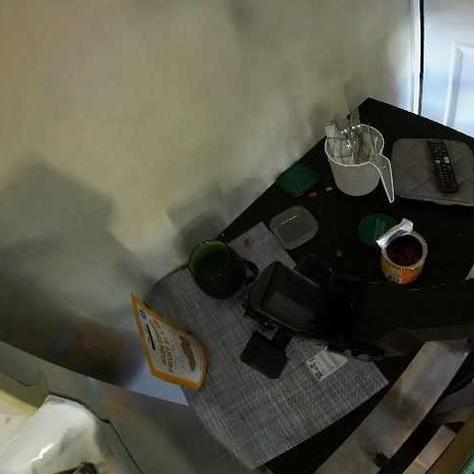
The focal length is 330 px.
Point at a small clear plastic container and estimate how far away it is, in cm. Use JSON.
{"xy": [292, 227], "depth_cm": 72.0}
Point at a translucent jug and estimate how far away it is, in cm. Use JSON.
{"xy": [357, 179], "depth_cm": 65.6}
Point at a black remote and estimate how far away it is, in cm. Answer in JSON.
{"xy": [434, 147], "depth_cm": 69.2}
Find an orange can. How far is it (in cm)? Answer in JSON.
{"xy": [396, 234], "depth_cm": 57.0}
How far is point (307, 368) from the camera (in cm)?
54.2
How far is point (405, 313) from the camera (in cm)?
26.0
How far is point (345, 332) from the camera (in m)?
0.305
